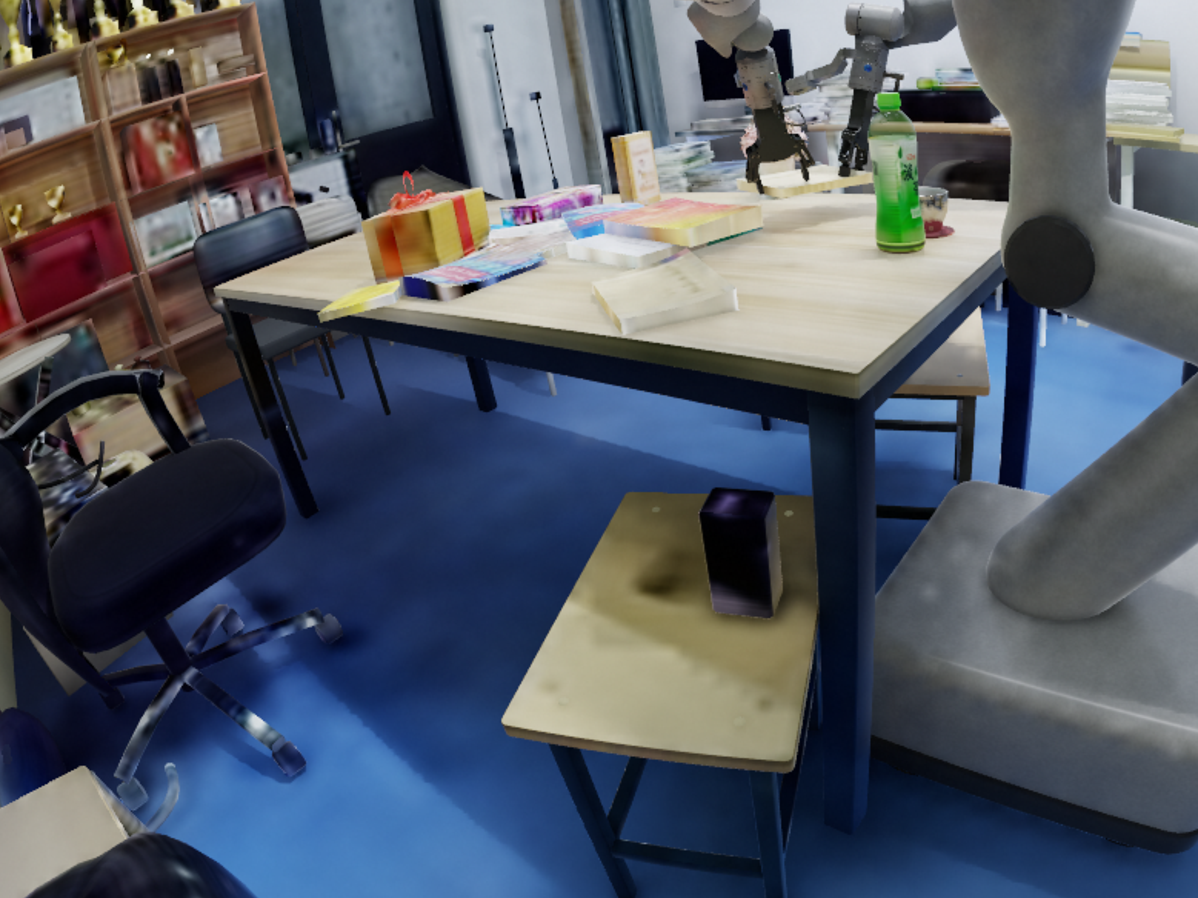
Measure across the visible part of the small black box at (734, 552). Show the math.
Actual size ≈ 7.9 cm
Edge pixels: (704, 555), (779, 549)
Apparent size = √((779 − 704)² + (555 − 549)²) = 75 px
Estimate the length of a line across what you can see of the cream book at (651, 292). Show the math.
Actual size ≈ 14.8 cm
Edge pixels: (600, 303), (722, 277)
Apparent size = √((722 − 600)² + (303 − 277)²) = 125 px
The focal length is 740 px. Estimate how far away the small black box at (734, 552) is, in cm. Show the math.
Depth = focal length × actual size ÷ apparent size = 740 × 7.9 ÷ 75 = 77.9 cm
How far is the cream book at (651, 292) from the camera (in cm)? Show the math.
Depth = focal length × actual size ÷ apparent size = 740 × 14.8 ÷ 125 = 87.6 cm
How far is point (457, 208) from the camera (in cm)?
120.2
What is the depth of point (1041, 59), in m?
0.60
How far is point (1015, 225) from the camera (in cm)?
75.1
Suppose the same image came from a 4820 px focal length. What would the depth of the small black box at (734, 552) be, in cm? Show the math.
Depth = focal length × actual size ÷ apparent size = 4820 × 7.9 ÷ 75 = 507.7 cm
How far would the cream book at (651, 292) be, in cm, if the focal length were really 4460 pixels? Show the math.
Depth = focal length × actual size ÷ apparent size = 4460 × 14.8 ÷ 125 = 528.1 cm
